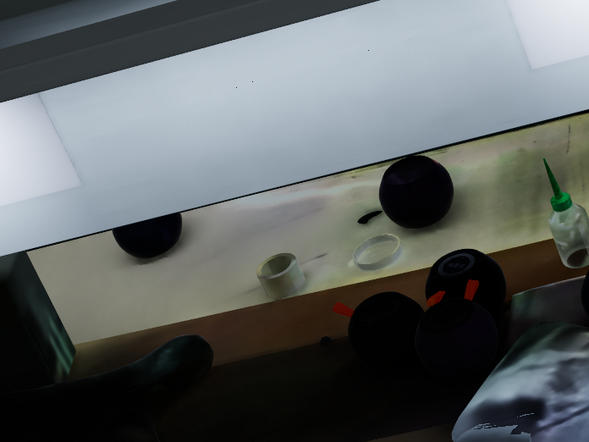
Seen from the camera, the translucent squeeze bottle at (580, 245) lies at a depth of 4.09 m.
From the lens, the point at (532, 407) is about 3.73 m away.
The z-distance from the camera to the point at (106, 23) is 3.23 m.
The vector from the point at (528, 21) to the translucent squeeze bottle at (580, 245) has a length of 0.91 m.
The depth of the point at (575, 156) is 4.44 m.
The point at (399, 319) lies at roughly 4.02 m from the camera.
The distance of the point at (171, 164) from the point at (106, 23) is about 0.29 m.
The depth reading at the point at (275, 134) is 3.40 m.
